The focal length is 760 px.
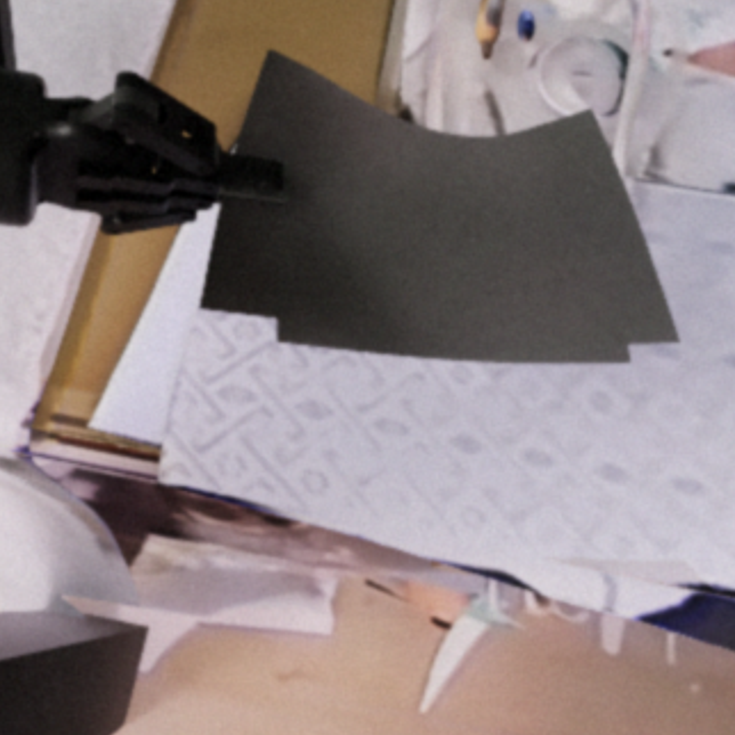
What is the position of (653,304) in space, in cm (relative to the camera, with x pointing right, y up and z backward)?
(16.9, 4.2, -46.4)

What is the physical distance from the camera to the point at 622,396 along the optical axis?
0.511 meters

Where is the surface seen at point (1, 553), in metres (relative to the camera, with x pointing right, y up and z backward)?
(-0.461, -0.223, -0.954)

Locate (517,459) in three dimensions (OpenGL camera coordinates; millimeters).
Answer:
(92, -53, -497)

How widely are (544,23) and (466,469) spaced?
370 millimetres

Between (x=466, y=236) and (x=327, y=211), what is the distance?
0.083 meters

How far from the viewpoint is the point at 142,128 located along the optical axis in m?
0.314

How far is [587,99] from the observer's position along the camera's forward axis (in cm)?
58.3

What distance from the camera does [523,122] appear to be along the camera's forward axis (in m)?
0.571

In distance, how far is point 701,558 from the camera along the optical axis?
501 mm

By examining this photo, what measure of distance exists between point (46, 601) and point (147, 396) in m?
0.779

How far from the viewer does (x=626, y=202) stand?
1.568 feet

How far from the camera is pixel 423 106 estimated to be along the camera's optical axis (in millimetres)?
566

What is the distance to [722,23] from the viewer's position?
626 mm

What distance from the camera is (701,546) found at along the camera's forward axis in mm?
502

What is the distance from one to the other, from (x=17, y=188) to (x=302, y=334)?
0.491 ft
